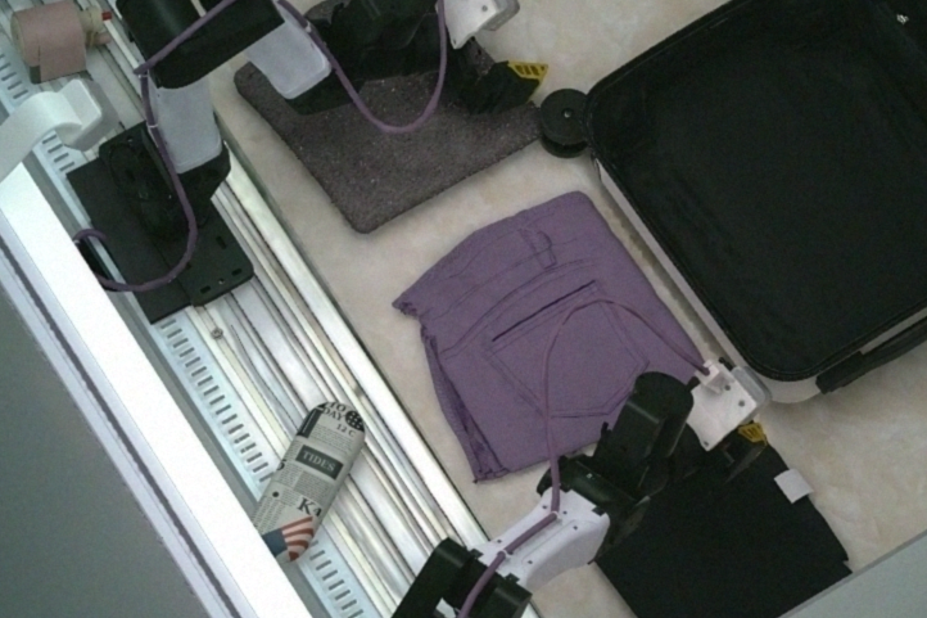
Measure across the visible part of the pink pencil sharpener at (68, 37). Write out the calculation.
Actual size: about 8.8 cm
Edge pixels: (15, 50), (102, 30)
Size in pixels = sqrt((102 - 15)^2 + (50 - 30)^2) = 89 px
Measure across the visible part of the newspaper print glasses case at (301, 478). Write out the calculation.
Actual size: about 6.2 cm
Edge pixels: (278, 465), (335, 497)
Size in pixels = sqrt((335 - 278)^2 + (497 - 465)^2) = 65 px
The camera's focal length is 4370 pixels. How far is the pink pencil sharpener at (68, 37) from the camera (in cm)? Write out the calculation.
Distance = focal length * actual size / size in pixels = 4370 * 8.8 / 89 = 432.1 cm
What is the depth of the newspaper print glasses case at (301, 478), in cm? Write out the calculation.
Distance = focal length * actual size / size in pixels = 4370 * 6.2 / 65 = 416.8 cm
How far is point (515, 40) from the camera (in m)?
4.39
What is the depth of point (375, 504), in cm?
419.0
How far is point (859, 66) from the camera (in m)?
4.35
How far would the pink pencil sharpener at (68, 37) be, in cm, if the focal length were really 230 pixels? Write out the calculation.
Distance = focal length * actual size / size in pixels = 230 * 8.8 / 89 = 22.7 cm
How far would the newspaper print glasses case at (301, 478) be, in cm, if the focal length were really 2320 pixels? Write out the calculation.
Distance = focal length * actual size / size in pixels = 2320 * 6.2 / 65 = 221.3 cm
